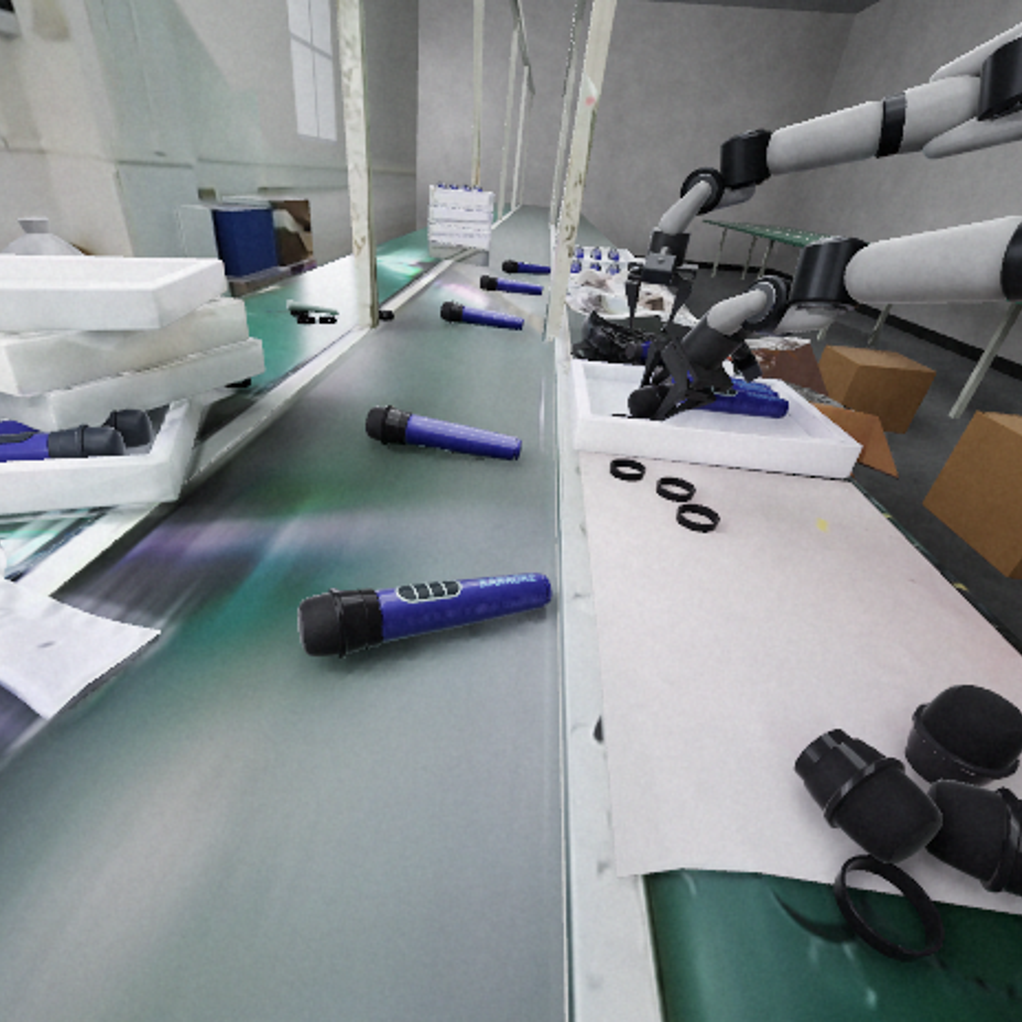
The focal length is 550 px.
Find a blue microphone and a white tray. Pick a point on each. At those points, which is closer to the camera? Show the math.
Blue microphone: pixel (371, 624), depth ≈ 38.8 cm
White tray: pixel (798, 439), depth ≈ 68.7 cm
Comparison: 38.8 < 68.7
Closer: blue microphone
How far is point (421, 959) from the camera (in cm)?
25.5
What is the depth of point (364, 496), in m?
0.608
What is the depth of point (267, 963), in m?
0.249
